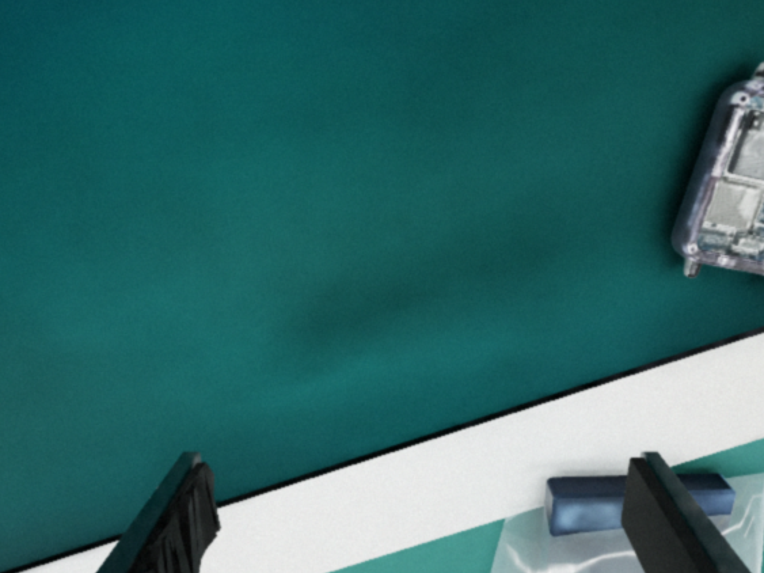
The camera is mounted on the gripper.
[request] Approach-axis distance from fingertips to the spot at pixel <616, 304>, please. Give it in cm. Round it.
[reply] 4 cm
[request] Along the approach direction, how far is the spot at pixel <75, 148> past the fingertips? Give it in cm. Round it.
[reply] 4 cm
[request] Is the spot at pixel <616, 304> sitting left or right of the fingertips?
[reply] Right
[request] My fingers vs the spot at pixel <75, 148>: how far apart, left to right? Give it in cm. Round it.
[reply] 9 cm to the left
